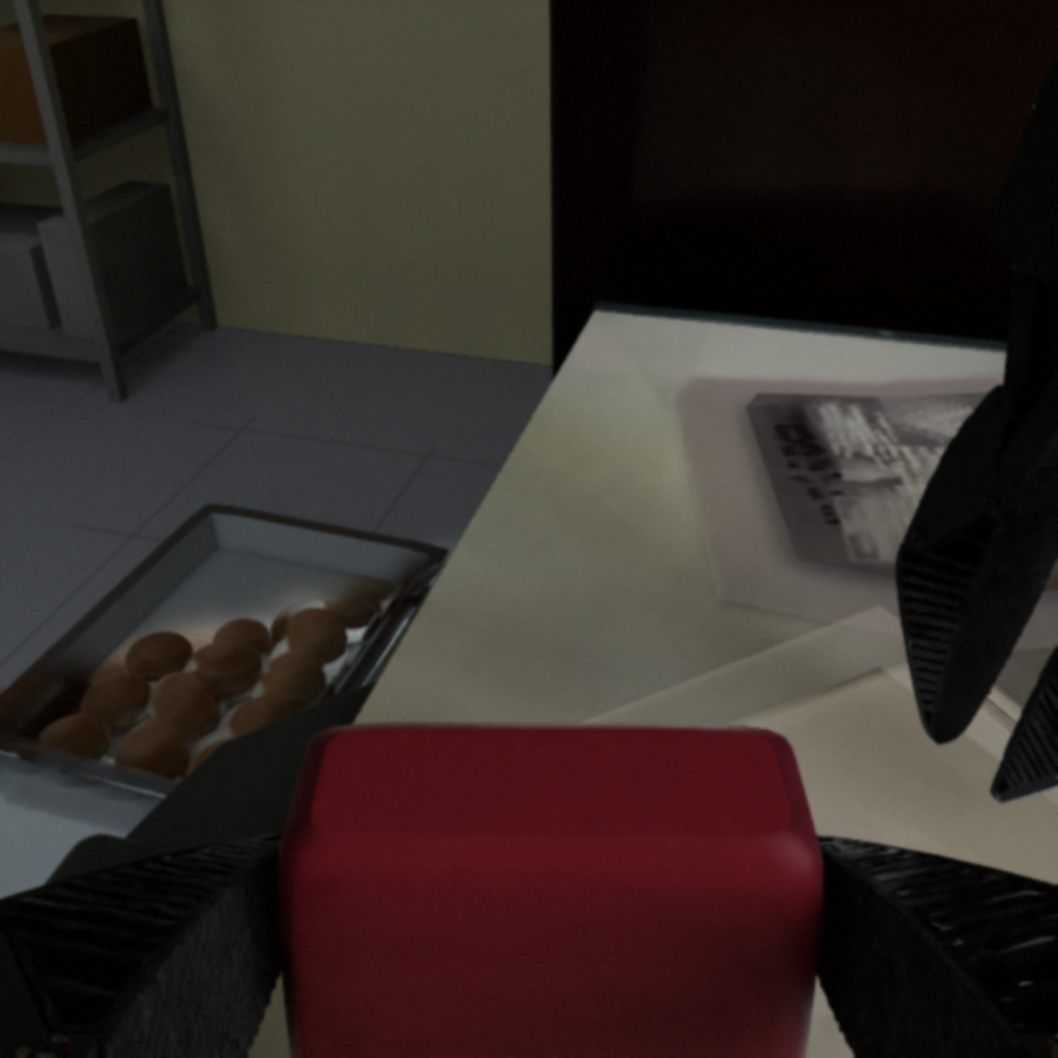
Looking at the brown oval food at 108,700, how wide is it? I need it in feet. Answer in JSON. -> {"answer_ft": 0.3}
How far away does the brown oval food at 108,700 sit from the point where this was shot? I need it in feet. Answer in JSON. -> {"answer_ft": 4.9}
